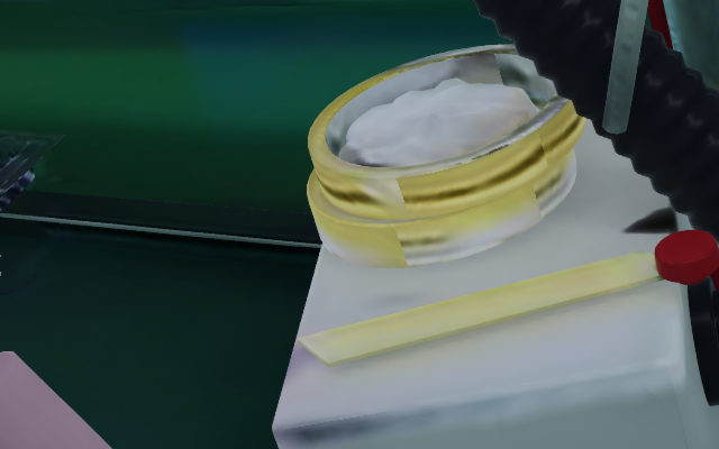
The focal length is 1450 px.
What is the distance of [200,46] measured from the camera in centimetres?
110.6

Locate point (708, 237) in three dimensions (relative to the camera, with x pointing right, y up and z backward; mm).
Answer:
(102, -4, -425)

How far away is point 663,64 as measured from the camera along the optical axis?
1.426ft

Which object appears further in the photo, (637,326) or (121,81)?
(121,81)

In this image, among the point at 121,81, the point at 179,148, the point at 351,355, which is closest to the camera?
the point at 351,355

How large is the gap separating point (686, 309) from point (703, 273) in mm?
34

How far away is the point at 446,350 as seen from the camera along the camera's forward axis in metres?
0.443

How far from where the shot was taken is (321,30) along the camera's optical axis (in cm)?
105.7

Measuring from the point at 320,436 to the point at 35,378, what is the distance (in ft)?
0.392

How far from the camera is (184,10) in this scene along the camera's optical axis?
3.905 ft

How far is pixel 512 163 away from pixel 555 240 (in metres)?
0.030

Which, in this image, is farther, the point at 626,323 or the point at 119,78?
the point at 119,78

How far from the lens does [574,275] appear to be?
449 millimetres

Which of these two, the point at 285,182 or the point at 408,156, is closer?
the point at 408,156

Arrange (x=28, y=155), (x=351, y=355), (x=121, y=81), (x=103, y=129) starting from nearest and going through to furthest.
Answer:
1. (x=351, y=355)
2. (x=28, y=155)
3. (x=103, y=129)
4. (x=121, y=81)

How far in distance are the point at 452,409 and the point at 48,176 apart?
0.608 m

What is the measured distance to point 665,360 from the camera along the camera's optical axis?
0.407 meters

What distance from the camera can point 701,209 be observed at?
0.443 metres

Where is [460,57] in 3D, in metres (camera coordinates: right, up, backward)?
(0.037, 0.062, -0.540)

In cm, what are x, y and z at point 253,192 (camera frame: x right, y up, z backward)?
(-6.3, 1.9, -86.3)

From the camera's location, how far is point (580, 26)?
431 millimetres

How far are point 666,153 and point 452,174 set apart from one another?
7.1cm
